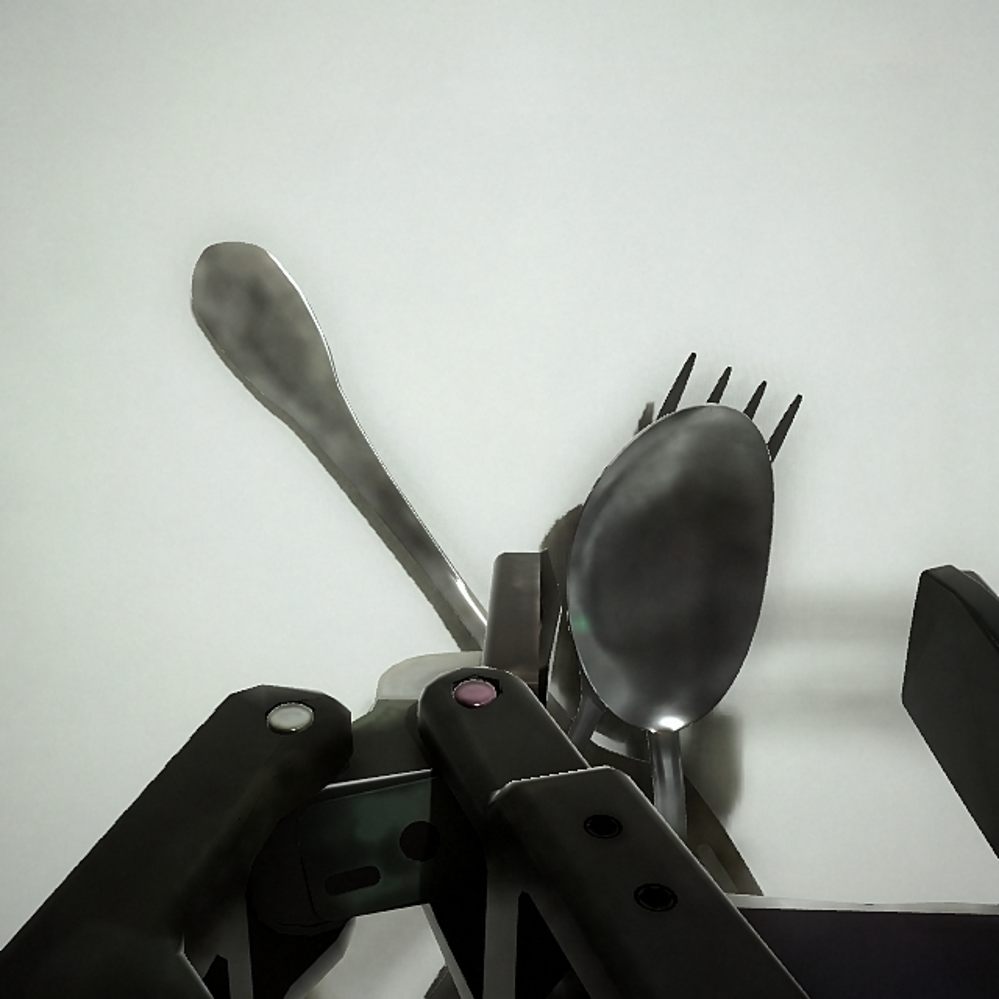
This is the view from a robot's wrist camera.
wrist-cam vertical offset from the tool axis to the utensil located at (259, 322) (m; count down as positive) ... -0.030
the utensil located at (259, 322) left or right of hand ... left
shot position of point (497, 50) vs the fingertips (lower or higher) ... higher
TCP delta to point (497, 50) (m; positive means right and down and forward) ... -0.034, -0.075, 0.067
